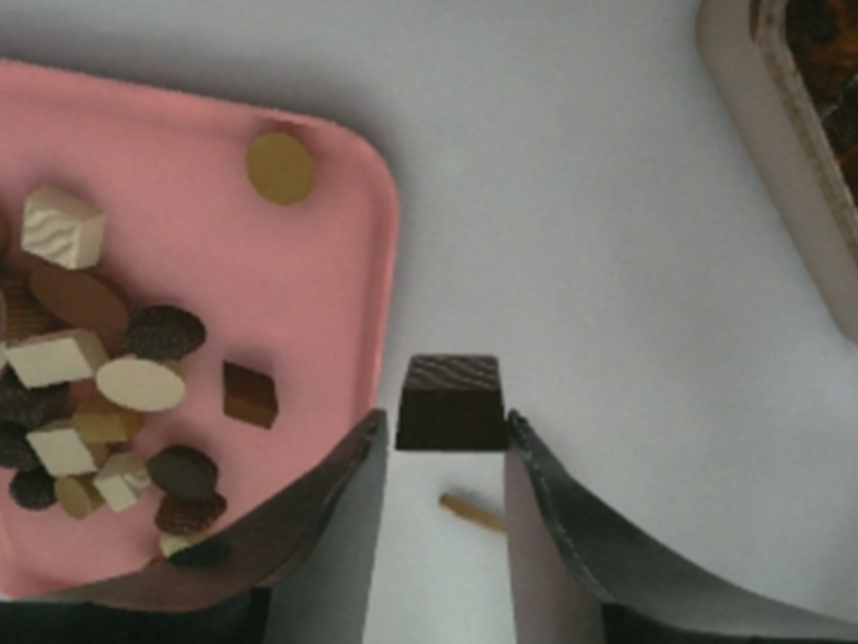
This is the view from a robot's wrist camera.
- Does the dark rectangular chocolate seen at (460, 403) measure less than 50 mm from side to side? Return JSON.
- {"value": true}
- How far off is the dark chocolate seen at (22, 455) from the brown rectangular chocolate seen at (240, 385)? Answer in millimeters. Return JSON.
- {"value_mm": 123}
